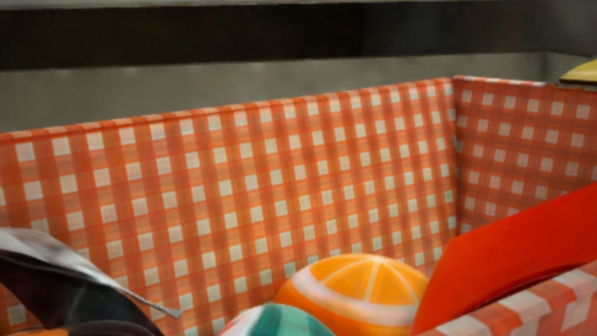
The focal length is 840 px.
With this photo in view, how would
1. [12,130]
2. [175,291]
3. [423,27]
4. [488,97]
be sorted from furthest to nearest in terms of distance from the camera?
[423,27] > [12,130] > [488,97] > [175,291]

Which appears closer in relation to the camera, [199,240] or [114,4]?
[199,240]

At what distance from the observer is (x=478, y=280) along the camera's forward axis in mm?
235

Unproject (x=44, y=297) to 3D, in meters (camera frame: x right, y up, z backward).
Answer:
(-0.061, -0.031, -0.204)

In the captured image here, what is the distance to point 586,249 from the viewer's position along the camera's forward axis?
0.710 feet

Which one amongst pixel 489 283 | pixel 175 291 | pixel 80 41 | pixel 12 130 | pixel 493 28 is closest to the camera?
pixel 489 283

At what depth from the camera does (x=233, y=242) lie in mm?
276

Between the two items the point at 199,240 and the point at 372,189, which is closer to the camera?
the point at 199,240

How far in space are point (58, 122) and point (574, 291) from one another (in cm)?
41.7

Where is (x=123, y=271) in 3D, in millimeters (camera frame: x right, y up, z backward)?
(-52, -31, -251)

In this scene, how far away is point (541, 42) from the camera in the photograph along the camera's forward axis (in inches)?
23.39

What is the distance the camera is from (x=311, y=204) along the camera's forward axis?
29.8 centimetres

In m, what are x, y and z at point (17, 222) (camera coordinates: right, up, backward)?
(-0.077, -0.015, -0.231)

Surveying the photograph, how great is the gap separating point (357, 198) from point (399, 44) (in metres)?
0.605

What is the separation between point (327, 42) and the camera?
1010mm

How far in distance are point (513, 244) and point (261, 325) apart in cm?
8.8

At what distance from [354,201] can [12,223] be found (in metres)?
0.127

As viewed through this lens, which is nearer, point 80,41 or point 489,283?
point 489,283

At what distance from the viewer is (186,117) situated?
0.268 m

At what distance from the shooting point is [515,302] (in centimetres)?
9.8

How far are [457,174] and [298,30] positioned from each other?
0.677m

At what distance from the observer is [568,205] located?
0.251 m

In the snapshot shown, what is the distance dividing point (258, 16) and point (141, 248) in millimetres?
758
